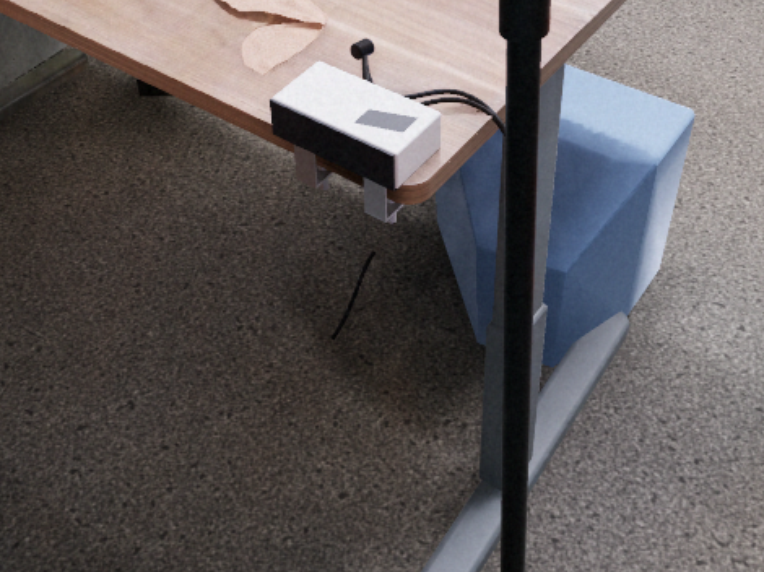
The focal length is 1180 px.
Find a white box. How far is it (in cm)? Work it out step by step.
Position in the image: (353, 127)
Opposite edges: (282, 89), (428, 157)
Apparent span = √((428 − 282)² + (157 − 89)²) = 161 px
True span ≈ 14.9 cm
Distance from the camera = focal length × true span / apparent span = 1180 × 14.9 / 161 = 109.2 cm
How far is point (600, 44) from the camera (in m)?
2.657
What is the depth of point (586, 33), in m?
1.239
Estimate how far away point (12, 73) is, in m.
2.614
